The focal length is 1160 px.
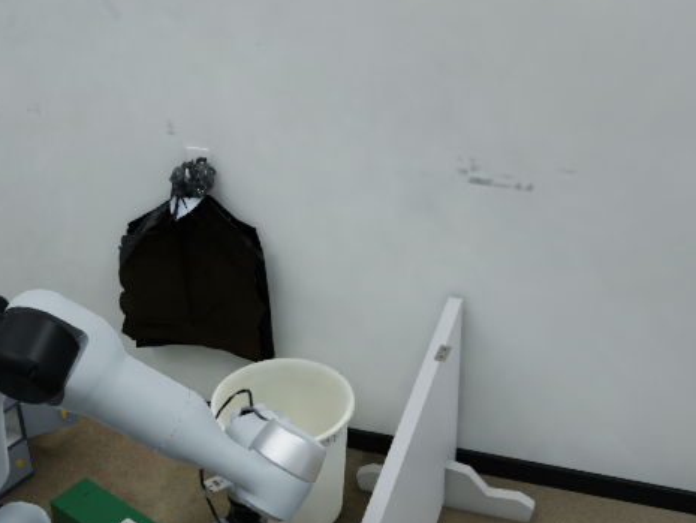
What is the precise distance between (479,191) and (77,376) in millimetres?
901

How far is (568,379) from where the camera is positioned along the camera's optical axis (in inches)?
85.49

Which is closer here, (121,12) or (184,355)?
(121,12)

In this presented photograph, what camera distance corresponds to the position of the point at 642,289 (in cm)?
203.1

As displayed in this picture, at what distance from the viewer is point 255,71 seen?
204.1 cm

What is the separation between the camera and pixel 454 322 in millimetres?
2078

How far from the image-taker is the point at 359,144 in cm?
205.3

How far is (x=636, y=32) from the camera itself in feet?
5.937

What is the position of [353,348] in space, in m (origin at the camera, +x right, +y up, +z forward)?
(0.012, -0.170, 2.284)

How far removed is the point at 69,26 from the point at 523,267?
92.8 centimetres

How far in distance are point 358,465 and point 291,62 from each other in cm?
84.3

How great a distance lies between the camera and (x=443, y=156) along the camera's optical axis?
2016 mm

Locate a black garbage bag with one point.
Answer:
(178, 249)

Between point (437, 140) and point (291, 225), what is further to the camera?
point (291, 225)

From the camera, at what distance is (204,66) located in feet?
6.781

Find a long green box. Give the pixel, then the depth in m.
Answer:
(89,517), 2.162 m

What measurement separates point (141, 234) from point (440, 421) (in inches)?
26.31

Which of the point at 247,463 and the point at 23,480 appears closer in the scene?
the point at 247,463

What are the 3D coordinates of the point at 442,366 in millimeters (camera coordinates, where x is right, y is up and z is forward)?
(162, -180, 2010)
